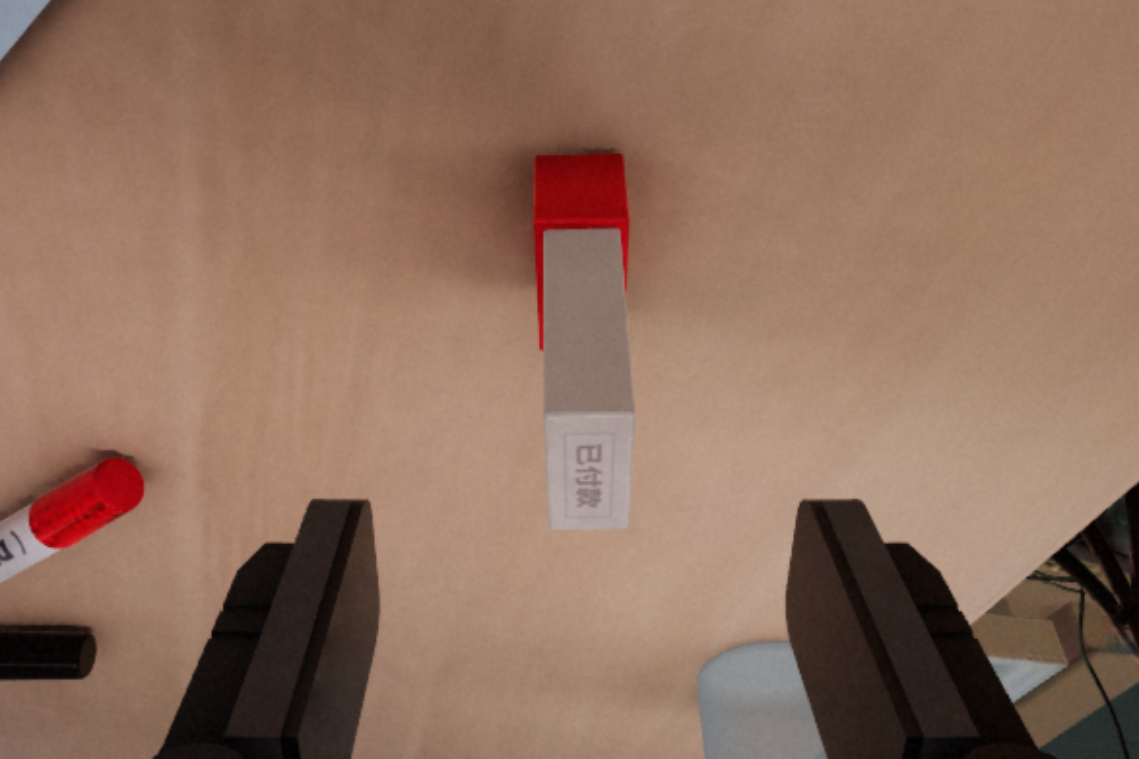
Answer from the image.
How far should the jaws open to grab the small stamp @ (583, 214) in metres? Looks like 0.015 m.
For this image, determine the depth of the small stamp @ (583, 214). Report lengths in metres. It's roughly 0.187 m from the lens.
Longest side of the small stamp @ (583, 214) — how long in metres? Looks like 0.074 m.
